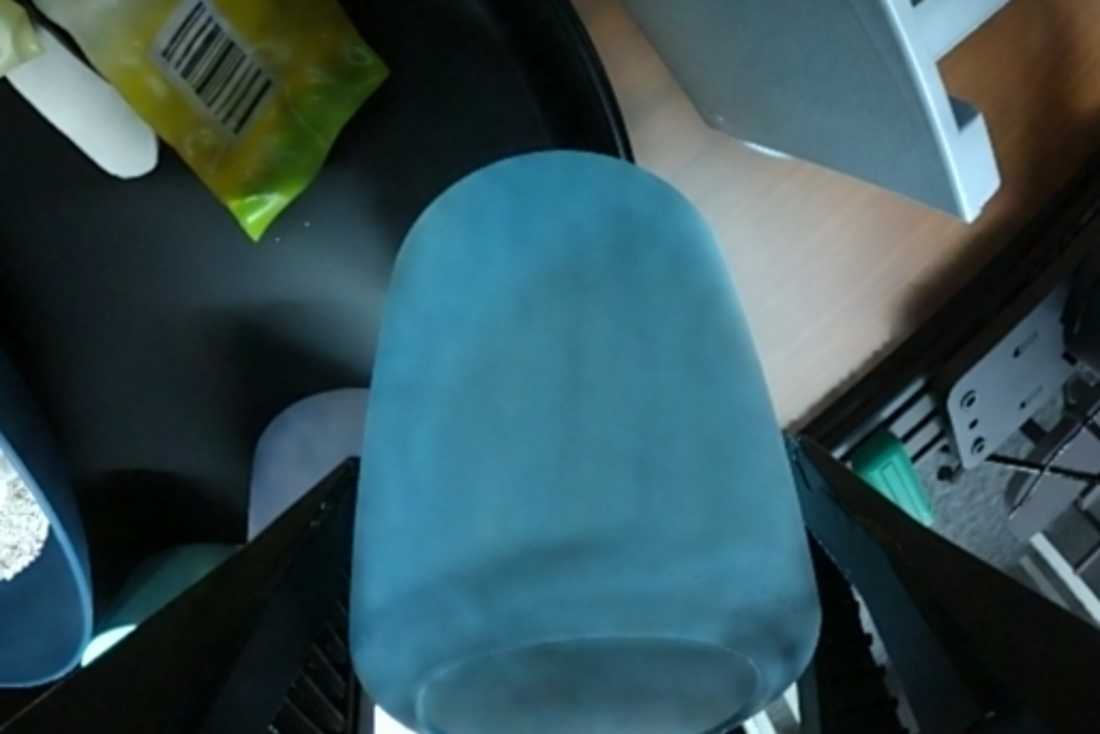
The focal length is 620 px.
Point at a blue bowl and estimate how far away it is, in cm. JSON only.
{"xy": [24, 619], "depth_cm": 16.3}
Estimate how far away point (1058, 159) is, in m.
0.207
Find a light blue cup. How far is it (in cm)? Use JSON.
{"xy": [584, 531], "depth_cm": 5.2}
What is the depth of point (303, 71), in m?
0.118
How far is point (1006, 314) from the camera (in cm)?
20.2
